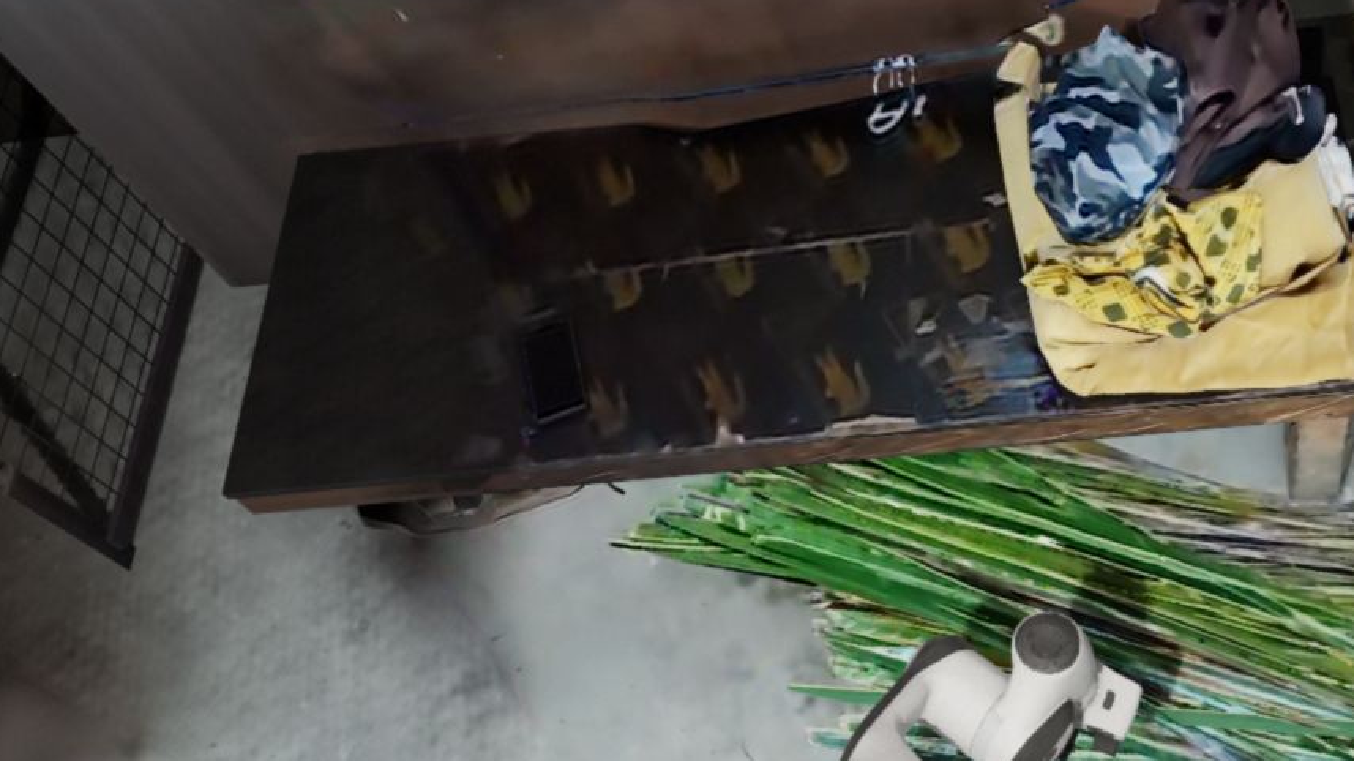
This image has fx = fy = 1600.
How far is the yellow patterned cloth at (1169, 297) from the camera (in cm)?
191.0
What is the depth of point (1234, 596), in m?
2.20
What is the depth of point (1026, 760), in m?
1.68
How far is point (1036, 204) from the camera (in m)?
2.11
